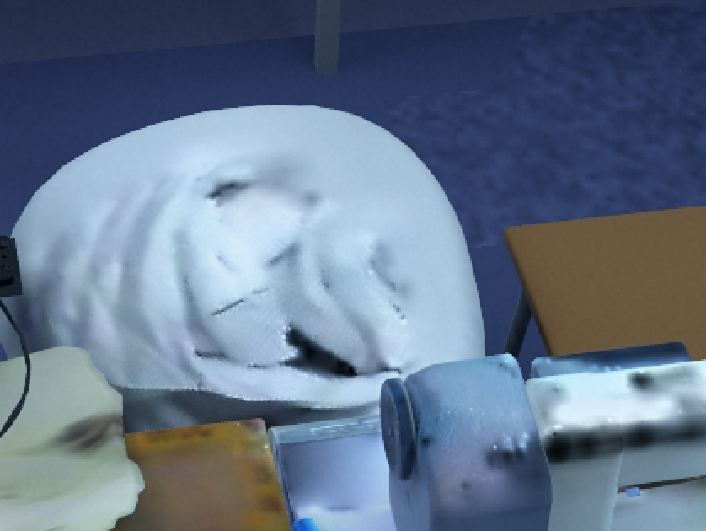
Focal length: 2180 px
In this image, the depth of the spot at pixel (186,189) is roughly 2.48 m.
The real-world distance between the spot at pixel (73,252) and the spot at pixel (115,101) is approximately 1.37 m.
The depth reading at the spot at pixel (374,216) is 2.44 m.
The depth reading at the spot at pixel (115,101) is 3.79 m.
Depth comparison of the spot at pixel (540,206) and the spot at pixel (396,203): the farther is the spot at pixel (540,206).
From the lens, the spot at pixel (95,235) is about 2.46 m away.
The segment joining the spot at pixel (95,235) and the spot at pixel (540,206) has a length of 1.32 m.
